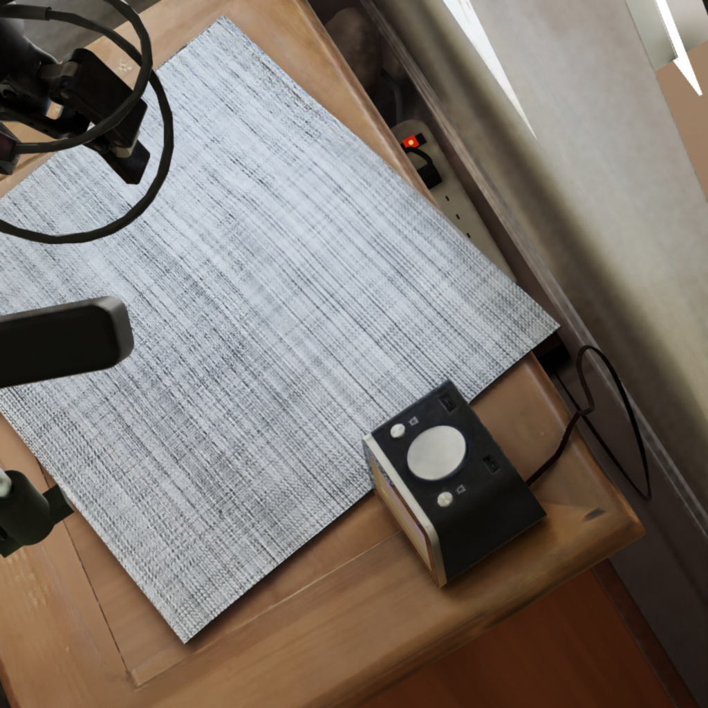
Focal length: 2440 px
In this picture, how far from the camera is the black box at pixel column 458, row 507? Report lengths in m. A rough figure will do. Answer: ~1.5 metres
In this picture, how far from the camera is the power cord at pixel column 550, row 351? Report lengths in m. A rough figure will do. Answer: ~2.4 metres
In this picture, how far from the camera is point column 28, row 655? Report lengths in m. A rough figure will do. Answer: ~1.7 metres
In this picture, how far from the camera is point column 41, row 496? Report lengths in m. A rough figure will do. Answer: ~1.2 metres
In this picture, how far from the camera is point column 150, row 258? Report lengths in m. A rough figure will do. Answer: ~1.8 metres
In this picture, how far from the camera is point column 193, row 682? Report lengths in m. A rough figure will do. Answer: ~1.6 metres
